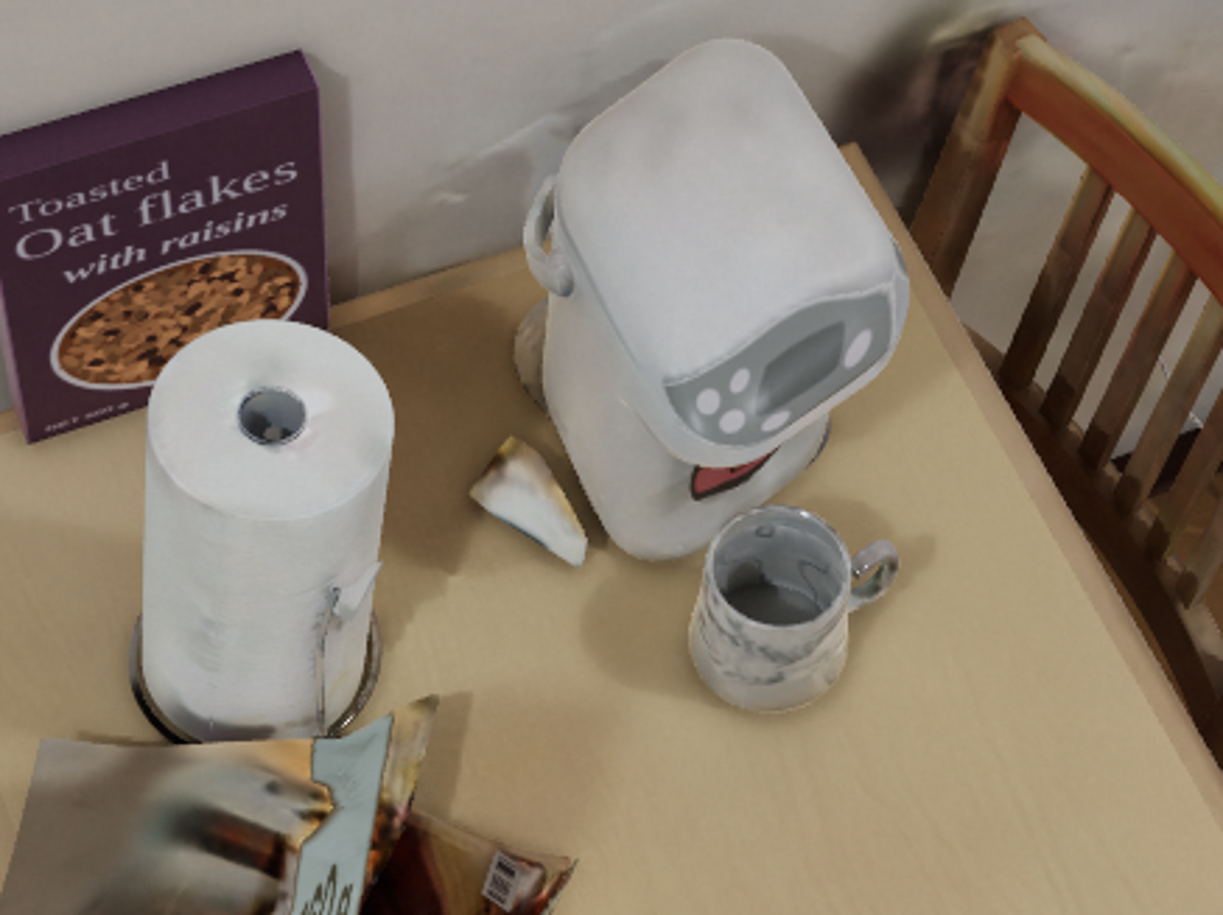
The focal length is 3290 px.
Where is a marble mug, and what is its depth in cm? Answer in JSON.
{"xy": [785, 569], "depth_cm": 221.6}
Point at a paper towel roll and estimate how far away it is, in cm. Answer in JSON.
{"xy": [261, 524], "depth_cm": 188.8}
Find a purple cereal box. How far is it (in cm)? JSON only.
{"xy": [135, 256], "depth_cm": 211.2}
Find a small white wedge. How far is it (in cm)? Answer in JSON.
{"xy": [524, 485], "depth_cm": 221.7}
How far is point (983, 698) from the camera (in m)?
2.202
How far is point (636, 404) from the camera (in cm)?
208.3
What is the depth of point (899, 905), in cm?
210.7
